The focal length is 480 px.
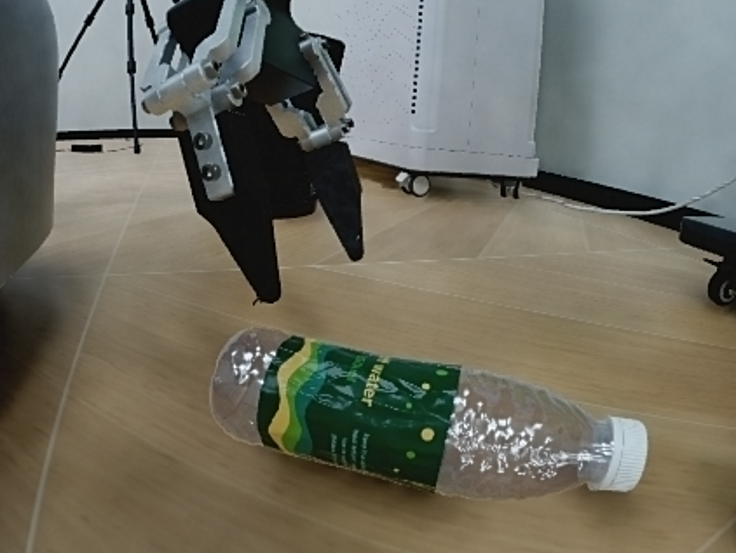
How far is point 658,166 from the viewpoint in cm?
92.9

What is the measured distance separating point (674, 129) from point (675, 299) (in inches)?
25.17

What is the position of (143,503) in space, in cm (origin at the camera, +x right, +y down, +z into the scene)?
(-8.9, 9.1, 16.3)

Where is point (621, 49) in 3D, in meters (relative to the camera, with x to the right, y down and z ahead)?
(0.624, -0.547, 0.968)

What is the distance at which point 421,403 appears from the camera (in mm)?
169

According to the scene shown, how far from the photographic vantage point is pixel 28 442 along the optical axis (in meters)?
0.178

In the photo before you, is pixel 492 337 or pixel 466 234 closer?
pixel 492 337

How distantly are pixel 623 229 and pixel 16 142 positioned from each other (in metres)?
0.933

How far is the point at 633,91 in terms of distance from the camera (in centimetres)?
96.0

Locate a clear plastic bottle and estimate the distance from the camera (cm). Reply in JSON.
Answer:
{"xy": [475, 450], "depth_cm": 15.9}

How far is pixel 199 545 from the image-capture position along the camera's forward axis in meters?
0.149

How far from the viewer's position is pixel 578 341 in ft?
1.129

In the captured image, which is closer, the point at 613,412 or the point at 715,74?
the point at 613,412

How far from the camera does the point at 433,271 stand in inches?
19.26

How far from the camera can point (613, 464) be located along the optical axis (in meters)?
0.157

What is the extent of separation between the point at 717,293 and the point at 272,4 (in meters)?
0.511

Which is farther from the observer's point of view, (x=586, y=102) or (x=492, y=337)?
(x=586, y=102)

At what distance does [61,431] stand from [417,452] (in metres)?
0.168
